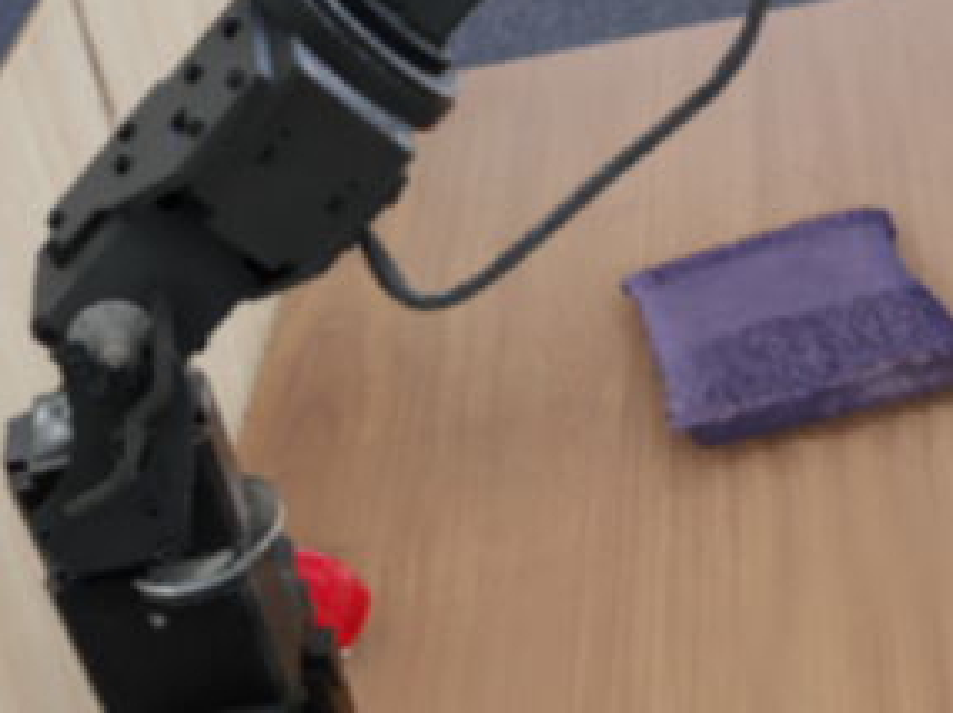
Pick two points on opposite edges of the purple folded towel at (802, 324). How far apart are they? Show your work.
Real size ≈ 9.4 cm
Opposite edges: (659, 369), (926, 287)
Size in pixels = √((926 − 659)² + (369 − 287)²) = 279 px
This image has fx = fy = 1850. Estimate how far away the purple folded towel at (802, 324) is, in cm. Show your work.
Distance = focal length × real size / size in pixels = 1850 × 9.4 / 279 = 62.3 cm
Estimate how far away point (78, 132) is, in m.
0.596
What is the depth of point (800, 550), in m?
0.575
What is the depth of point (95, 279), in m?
0.362
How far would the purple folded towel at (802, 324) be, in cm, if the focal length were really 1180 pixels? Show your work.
Distance = focal length × real size / size in pixels = 1180 × 9.4 / 279 = 39.8 cm
